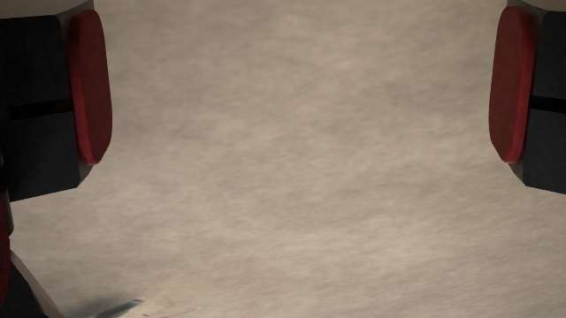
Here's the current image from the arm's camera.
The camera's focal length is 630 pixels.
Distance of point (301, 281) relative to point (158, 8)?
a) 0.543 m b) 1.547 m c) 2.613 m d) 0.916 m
a
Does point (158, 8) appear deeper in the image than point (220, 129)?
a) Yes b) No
b
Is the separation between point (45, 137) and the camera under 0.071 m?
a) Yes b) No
b
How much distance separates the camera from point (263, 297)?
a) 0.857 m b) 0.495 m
a
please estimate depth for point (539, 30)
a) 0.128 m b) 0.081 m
a
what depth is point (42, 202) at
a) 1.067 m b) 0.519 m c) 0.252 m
b
